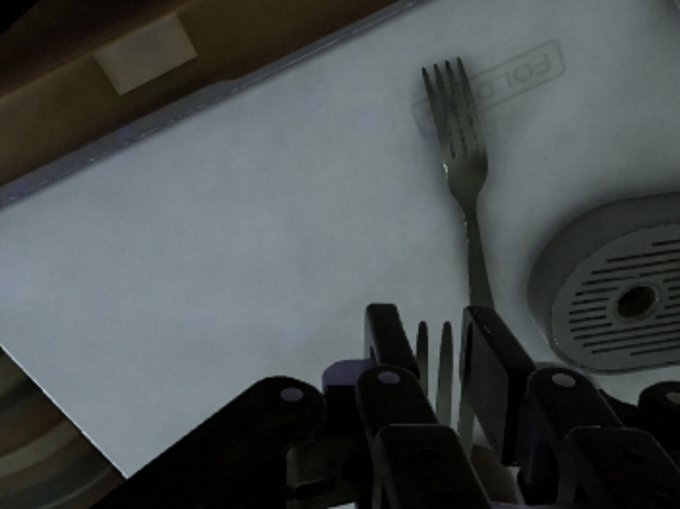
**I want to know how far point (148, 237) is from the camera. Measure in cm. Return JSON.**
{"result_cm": 34.7}

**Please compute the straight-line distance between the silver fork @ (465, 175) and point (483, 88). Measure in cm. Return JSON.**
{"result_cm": 4.4}

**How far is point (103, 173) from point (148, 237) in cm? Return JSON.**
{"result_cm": 4.2}

